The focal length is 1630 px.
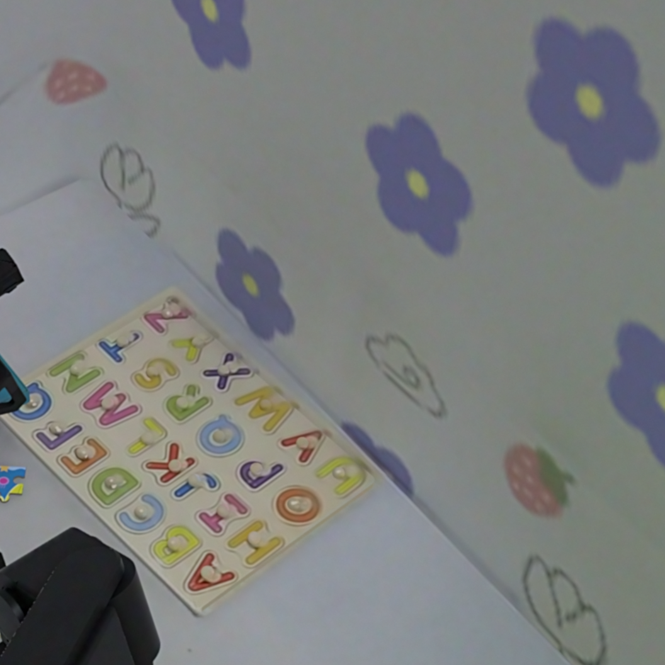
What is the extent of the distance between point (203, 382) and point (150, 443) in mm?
89

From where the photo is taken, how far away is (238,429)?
1.453m

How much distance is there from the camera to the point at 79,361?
4.880 feet

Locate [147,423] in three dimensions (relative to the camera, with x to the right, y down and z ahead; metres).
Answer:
(-0.164, 0.081, 1.446)

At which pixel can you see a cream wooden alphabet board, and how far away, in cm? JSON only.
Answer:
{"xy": [114, 410], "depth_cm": 145.2}

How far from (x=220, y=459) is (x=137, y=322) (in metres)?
0.179

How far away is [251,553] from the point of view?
53.67 inches

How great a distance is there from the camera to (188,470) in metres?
1.415

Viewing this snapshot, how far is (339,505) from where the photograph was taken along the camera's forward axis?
1407mm

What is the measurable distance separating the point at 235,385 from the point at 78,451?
16.4 centimetres

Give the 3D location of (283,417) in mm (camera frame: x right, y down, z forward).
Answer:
(-45, 76, 1468)

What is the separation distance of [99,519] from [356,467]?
0.229 m

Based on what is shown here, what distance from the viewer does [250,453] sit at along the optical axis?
1435 mm

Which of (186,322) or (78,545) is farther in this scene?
(186,322)

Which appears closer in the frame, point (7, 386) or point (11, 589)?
point (11, 589)

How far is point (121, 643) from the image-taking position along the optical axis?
3.123 feet

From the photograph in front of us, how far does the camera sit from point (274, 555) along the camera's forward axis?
53.82 inches

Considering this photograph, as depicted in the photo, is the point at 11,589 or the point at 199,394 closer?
the point at 11,589
